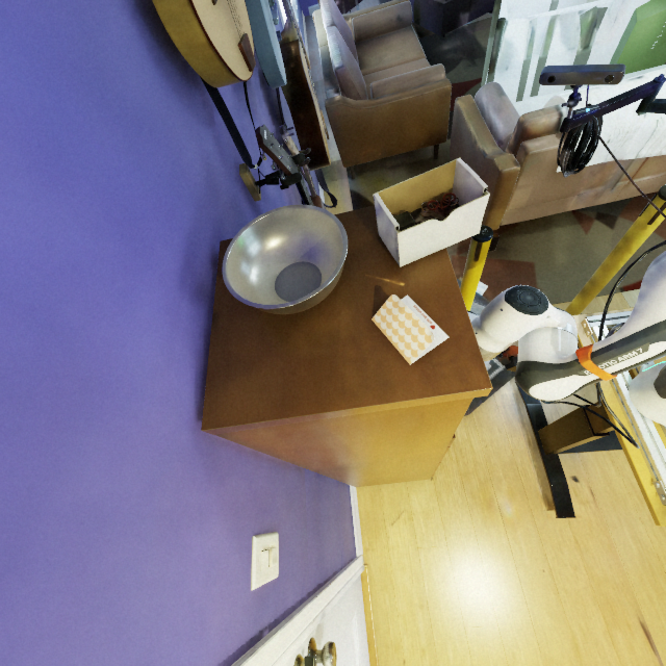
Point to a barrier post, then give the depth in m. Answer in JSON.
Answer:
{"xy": [643, 232], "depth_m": 1.123}

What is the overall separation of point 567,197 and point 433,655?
2398mm

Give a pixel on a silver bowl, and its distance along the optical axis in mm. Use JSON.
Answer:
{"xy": [284, 264], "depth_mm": 588}

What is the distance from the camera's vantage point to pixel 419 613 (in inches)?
58.31

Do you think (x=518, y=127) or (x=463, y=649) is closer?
(x=463, y=649)

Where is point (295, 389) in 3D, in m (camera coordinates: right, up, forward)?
(-0.054, -0.081, 0.479)

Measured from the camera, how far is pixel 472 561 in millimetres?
1524

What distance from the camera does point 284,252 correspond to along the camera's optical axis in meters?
0.589

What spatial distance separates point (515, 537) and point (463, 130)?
2286 millimetres

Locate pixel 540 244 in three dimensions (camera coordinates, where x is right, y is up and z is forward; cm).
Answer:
(135.4, 58.0, 218.4)

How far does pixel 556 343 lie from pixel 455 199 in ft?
1.022

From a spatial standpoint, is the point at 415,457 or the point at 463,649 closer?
the point at 415,457

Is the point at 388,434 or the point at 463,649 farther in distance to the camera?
the point at 463,649

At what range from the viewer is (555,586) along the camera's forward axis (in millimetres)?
1429

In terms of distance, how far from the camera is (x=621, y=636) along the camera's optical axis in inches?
52.11

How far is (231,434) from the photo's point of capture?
51.9 cm

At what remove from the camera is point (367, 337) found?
19.39 inches

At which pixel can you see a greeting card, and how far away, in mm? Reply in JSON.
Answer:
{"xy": [407, 333], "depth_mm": 464}

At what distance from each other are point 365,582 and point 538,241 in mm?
2218

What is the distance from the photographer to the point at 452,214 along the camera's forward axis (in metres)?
0.475

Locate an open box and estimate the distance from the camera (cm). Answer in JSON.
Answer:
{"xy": [467, 187], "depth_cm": 50.4}
